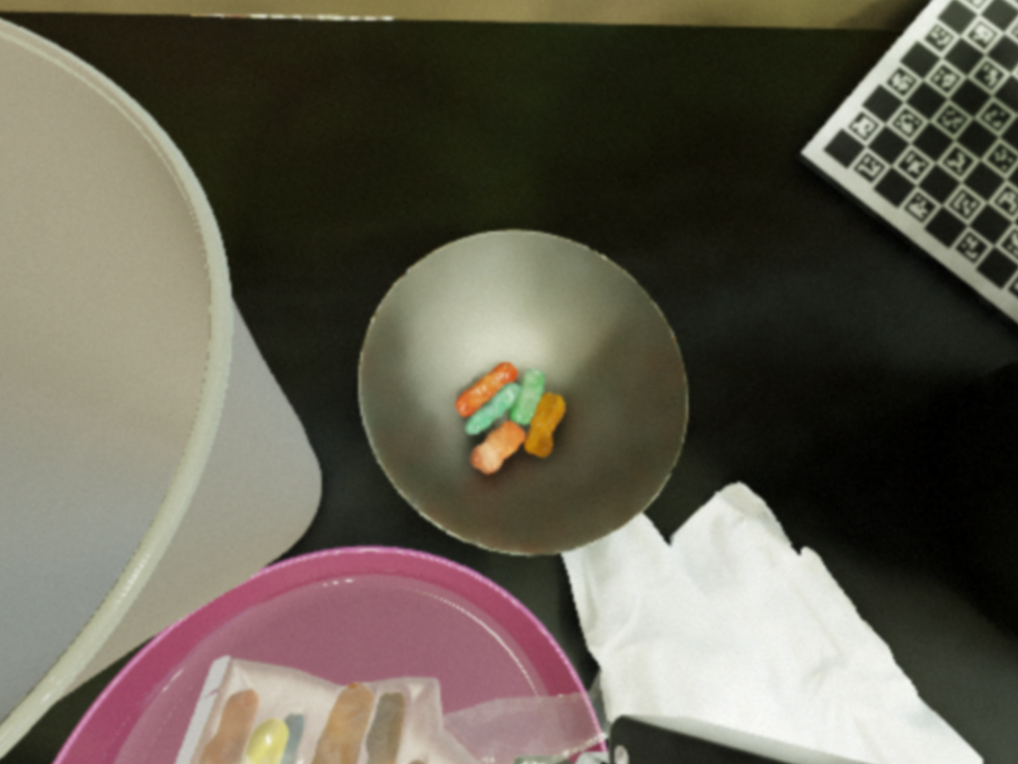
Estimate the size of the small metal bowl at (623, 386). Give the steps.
True span ≈ 12.7 cm
Opposite edges: (358, 392), (687, 392)
Span in the image = 687 - 358 = 329 px
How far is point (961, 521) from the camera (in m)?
0.25
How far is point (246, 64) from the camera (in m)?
0.27
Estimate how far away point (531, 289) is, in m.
0.23
